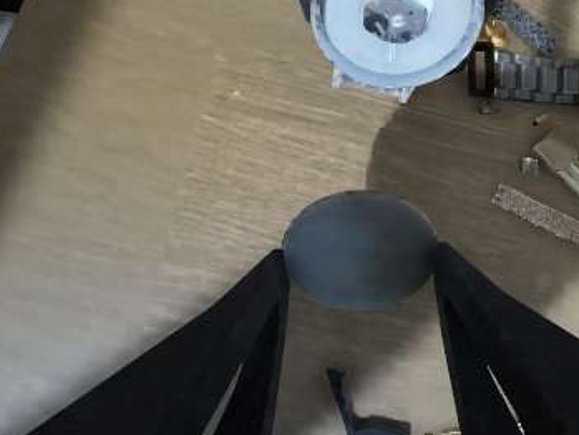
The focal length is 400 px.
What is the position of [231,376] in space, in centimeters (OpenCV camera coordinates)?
(-0.8, 2.7, 7.8)

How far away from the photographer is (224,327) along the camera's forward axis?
3.07 inches

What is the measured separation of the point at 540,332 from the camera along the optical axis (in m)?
0.060

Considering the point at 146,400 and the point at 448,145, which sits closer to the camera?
the point at 146,400

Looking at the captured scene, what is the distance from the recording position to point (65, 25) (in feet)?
0.703

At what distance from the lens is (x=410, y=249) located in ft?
0.355

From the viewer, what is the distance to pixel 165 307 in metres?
0.190

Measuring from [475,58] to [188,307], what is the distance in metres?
0.169

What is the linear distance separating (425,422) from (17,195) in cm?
20.1

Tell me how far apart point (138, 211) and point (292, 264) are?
103 millimetres

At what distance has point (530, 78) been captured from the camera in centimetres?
15.9

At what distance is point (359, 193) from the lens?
0.100m

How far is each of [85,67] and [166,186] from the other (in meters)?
0.071

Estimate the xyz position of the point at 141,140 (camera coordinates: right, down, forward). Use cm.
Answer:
(-6.0, -3.7, 20.0)

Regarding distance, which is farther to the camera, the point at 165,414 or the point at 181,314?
the point at 181,314

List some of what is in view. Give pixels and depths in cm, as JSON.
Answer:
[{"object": "wide grey steel watch band", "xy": [543, 87], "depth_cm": 15.8}]

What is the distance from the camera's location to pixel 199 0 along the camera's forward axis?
20.2cm
